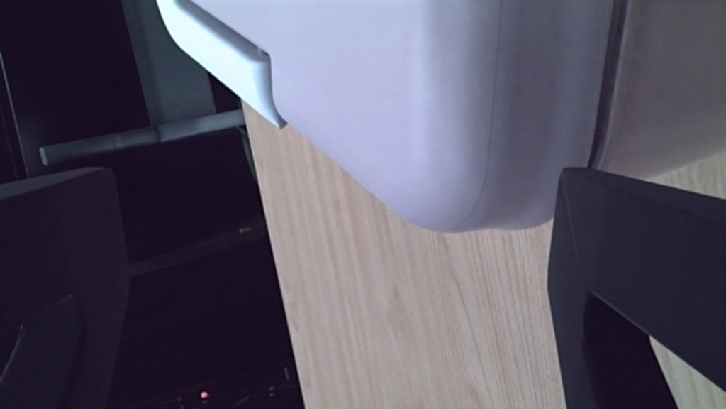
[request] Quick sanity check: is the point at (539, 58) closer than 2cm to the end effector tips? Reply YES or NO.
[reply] NO
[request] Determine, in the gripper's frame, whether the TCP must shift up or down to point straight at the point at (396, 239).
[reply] down
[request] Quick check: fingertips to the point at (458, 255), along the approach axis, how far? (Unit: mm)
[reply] 283mm
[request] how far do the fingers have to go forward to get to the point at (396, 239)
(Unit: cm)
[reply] 33.1cm
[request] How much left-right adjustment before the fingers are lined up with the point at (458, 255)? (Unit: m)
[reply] right 0.049m
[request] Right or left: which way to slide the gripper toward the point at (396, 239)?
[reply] right
